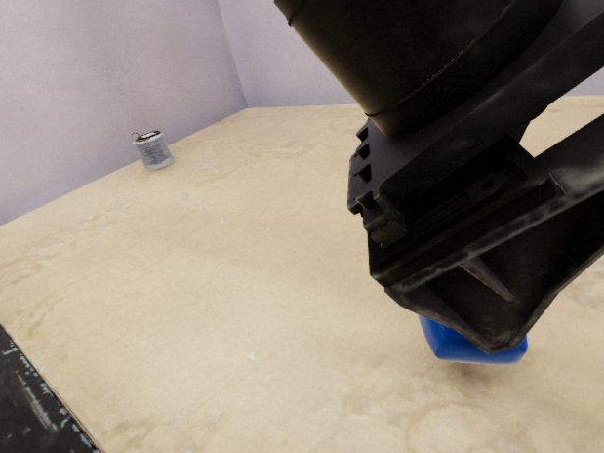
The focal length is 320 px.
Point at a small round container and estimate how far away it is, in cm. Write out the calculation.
Pixel: (153, 155)
Endpoints: (141, 160), (169, 151)
Size in pixels = √((169 − 141)² + (160 − 151)²) = 29 px
Physical size ≈ 5.5 cm
Distance from the camera = focal length × physical size ÷ size in pixels = 320 × 5.5 ÷ 29 = 60.7 cm
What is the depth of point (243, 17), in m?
0.784
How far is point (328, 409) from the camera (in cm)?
18.7
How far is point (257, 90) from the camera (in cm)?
89.1
